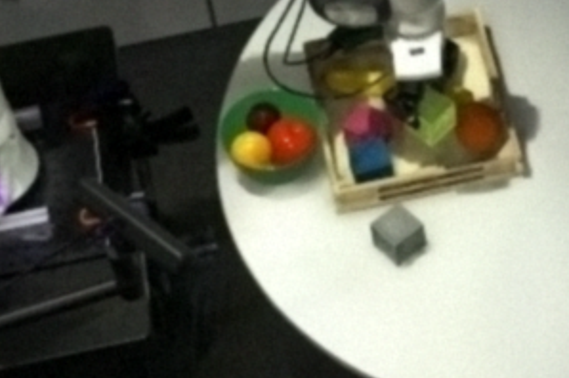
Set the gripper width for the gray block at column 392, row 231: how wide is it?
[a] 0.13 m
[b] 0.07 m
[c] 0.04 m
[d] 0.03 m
[b]

